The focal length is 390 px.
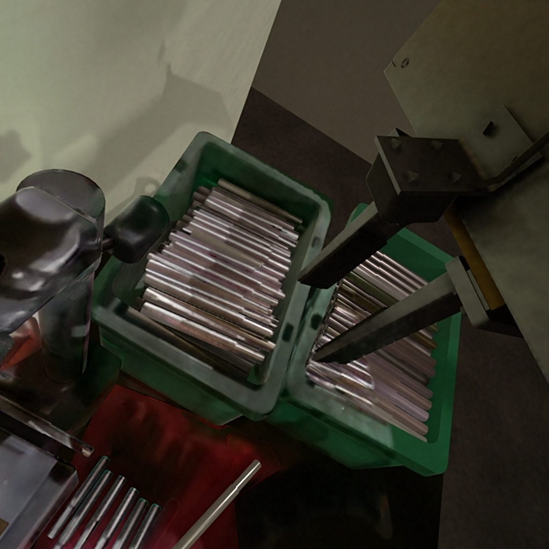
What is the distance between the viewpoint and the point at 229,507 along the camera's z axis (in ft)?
1.34

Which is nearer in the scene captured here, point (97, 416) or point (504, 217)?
point (504, 217)

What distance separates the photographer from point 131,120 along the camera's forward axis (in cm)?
39.8

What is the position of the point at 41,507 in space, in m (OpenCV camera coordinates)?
(-0.167, 0.167, 0.282)

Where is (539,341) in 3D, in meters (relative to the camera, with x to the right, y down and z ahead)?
(0.077, 0.019, 0.114)

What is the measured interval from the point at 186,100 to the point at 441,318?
1.435ft

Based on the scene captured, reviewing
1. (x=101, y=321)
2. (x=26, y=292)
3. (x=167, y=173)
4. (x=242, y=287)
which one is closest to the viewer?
(x=26, y=292)

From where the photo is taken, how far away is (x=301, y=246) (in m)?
0.53

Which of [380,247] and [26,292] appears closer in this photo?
[26,292]

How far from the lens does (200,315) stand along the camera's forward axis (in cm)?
36.7

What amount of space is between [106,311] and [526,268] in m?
0.31

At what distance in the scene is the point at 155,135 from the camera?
0.47 meters

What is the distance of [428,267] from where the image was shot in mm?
566

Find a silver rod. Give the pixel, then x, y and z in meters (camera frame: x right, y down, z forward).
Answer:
[81, 515], at (-0.174, 0.217, 0.354)

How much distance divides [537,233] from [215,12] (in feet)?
1.44

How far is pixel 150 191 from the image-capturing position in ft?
1.81

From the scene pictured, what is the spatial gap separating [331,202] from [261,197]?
0.10m

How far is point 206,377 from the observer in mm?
337
